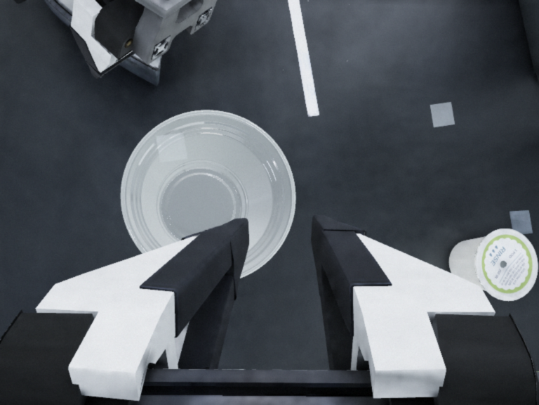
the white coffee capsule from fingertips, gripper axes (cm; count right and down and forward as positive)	(15.8, 10.3, 13.9)
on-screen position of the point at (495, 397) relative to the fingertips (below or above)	below
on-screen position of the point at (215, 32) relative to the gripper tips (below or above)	above
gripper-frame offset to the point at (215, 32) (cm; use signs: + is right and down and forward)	(-4.9, -3.2, 22.5)
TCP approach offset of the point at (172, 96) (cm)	19.0
